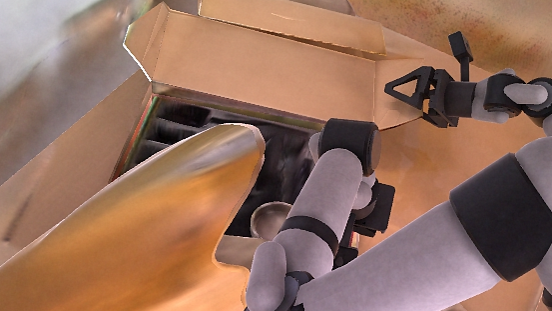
In this image, which is closer: the cardboard box seen at (x=255, y=87) or the spot at pixel (x=497, y=268)?
[A] the cardboard box seen at (x=255, y=87)
[B] the spot at pixel (x=497, y=268)
=> B
What distance separates the spot at pixel (x=191, y=158) from the camera?
[A] 149.9 centimeters
[B] 95.7 centimeters
[C] 234.7 centimeters
=> B
Depth of the spot at pixel (x=221, y=131) from the viewer?
[A] 96.9 centimeters
[B] 147.7 centimeters
[C] 224.9 centimeters
=> A
The spot at pixel (x=2, y=205): more than 250 centimeters from the lens or not?
[A] No
[B] Yes
=> A
The spot at pixel (x=248, y=65) vs the spot at pixel (x=419, y=35), which is nearer the lens?
[A] the spot at pixel (x=248, y=65)
[B] the spot at pixel (x=419, y=35)
=> A
Depth to the spot at pixel (x=445, y=203), please.
[A] 69.3 centimeters
[B] 128.9 centimeters
=> A
